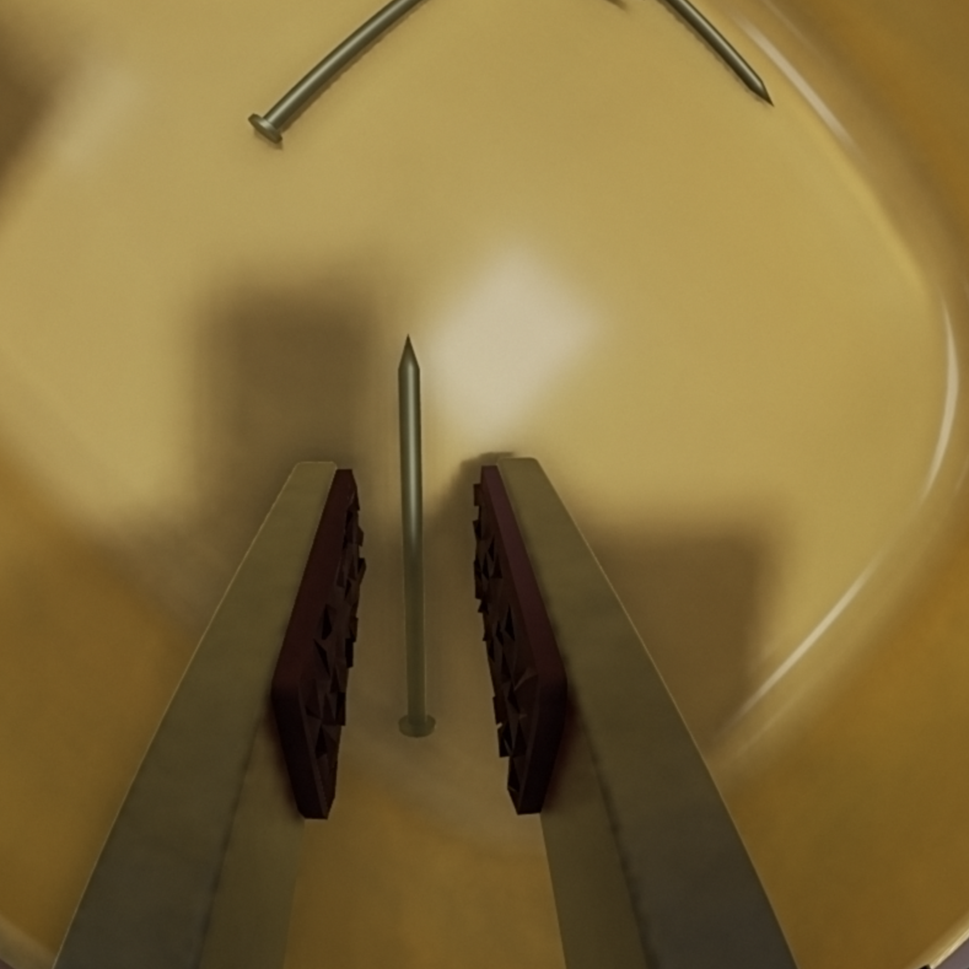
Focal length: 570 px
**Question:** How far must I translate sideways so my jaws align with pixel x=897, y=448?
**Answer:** right: 4 inches

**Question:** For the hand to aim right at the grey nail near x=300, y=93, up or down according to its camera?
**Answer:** up

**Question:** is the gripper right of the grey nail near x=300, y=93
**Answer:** yes

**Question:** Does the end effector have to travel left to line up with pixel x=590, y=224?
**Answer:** no

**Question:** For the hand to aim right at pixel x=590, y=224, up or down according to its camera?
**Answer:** up

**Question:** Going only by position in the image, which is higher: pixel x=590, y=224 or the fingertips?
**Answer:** pixel x=590, y=224

